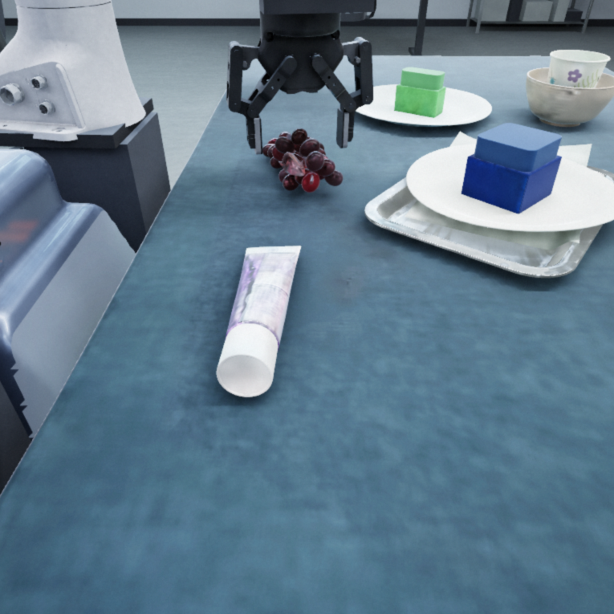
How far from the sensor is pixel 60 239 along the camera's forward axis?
553 millimetres

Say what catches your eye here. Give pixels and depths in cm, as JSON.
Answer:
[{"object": "blue toy block", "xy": [530, 164], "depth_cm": 45.7}, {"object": "dark red grapes", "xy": [307, 163], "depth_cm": 48.6}, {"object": "green toy block", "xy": [427, 97], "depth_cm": 72.3}, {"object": "white plate", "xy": [433, 176], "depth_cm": 54.3}, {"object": "beige bowl", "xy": [552, 110], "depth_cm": 68.8}, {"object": "silver metal tray", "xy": [382, 212], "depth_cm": 48.7}]

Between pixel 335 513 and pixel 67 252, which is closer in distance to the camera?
pixel 335 513

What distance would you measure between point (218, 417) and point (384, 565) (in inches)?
4.76

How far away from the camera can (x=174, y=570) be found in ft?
0.743

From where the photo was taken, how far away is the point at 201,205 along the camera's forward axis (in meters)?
0.515

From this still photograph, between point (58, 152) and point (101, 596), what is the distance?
2.004 ft

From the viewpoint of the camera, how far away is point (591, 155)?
62.7cm

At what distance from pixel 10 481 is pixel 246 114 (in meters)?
0.386

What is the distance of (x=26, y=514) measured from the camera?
0.248 metres

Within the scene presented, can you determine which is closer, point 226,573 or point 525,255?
point 226,573

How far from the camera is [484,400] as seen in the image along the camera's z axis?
0.307 metres

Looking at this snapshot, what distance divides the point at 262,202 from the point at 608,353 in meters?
0.337

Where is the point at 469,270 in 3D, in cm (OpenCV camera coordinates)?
(13.5, -3.1, 42.1)

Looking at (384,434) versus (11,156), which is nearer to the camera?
(384,434)

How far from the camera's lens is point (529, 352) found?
0.341 metres

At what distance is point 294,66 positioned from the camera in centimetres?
48.0

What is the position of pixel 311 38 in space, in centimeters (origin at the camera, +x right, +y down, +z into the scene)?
(0.5, -25.2, 47.7)
